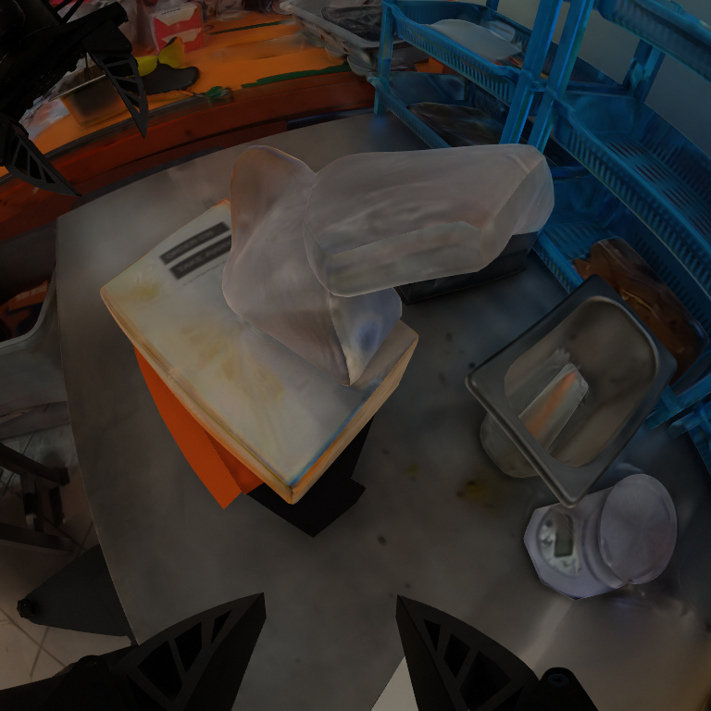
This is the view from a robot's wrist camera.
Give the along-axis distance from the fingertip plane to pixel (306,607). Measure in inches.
5.3 in.
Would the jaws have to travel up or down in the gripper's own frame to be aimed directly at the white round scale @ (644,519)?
Down.
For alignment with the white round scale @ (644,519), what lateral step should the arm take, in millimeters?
Right by 260 mm.
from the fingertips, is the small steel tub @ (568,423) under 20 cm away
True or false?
False.
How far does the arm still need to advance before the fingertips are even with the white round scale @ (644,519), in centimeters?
13.7 cm.
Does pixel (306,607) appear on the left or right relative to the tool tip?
Left.
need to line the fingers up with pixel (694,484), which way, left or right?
Right.
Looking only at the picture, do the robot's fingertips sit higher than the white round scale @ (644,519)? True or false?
False.
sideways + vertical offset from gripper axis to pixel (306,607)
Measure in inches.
Left by 0.9 in, down by 3.9 in.
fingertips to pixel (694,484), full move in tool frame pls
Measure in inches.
Right by 14.8 in, down by 2.1 in, forward by 7.1 in.
